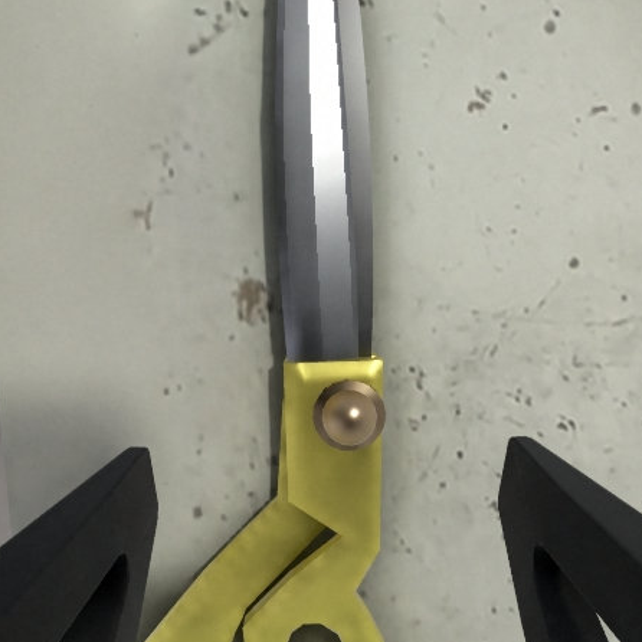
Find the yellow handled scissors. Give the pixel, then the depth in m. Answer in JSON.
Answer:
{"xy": [330, 91], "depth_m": 0.128}

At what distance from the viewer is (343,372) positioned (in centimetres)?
13.6

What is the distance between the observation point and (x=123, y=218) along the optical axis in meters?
0.14

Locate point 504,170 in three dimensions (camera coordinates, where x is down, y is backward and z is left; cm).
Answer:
(-3.7, -14.3, -4.5)

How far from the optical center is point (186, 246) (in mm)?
146

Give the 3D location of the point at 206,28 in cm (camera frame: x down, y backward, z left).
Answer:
(-7.0, -13.8, 2.7)

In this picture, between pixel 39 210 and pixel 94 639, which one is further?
pixel 39 210

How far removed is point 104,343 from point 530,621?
4.41 inches

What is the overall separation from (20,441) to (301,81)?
0.372 feet

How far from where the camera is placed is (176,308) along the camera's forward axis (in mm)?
148

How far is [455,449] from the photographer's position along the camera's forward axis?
0.504 feet

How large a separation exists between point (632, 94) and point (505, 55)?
0.03 meters

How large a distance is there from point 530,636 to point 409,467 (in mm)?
73

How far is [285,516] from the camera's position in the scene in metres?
0.15

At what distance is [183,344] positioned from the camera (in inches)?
5.90

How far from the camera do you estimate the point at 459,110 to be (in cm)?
14.1

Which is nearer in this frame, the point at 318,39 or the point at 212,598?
the point at 318,39

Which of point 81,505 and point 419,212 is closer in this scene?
point 81,505
